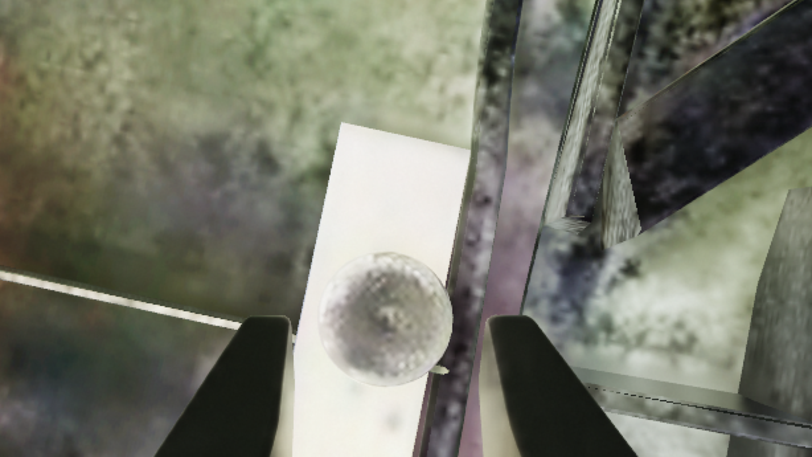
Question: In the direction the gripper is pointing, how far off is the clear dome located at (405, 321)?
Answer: It's 1.2 cm.

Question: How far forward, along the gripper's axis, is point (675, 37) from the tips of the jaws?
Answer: Roughly 4.5 cm.

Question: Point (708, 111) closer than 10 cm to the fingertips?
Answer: Yes.

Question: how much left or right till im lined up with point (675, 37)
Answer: 3.8 cm right to line up with point (675, 37).

